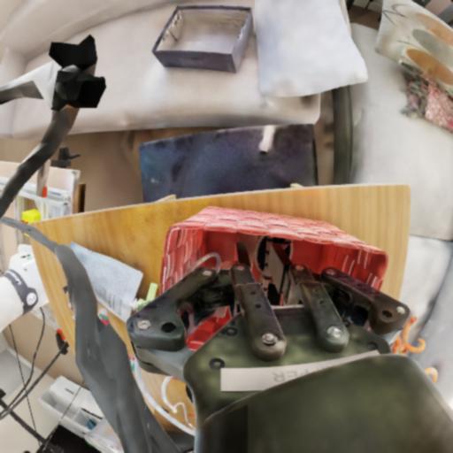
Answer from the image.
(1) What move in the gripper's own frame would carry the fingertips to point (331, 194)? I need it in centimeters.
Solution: right by 7.3 cm; up by 4.3 cm; forward by 2.9 cm
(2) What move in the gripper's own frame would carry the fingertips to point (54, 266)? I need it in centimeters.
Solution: left by 26.9 cm; down by 6.2 cm; forward by 7.7 cm
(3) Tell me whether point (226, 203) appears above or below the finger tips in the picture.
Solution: above
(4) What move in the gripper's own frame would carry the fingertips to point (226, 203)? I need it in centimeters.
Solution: left by 2.2 cm; up by 2.9 cm; forward by 4.4 cm
